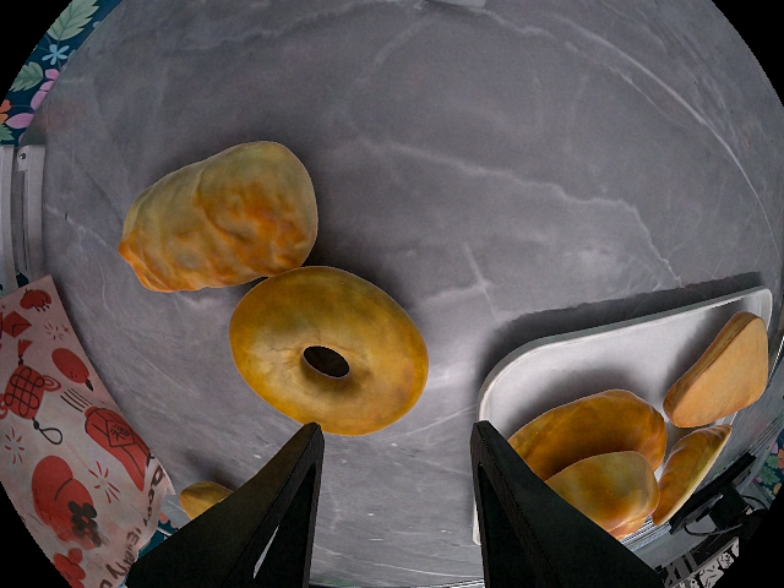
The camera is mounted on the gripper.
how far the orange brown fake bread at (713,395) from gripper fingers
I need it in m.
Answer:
0.233 m
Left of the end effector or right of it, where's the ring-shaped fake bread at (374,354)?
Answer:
left
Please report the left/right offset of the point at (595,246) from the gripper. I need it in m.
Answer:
0.100 m to the right
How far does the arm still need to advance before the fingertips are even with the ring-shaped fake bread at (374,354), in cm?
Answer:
3.6 cm
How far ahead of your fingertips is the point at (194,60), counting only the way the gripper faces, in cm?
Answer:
8.8 cm
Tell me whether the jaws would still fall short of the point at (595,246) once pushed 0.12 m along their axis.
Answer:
no
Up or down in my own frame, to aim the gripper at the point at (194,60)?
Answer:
up
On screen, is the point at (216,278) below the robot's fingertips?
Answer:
no
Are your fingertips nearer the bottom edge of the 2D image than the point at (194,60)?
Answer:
yes
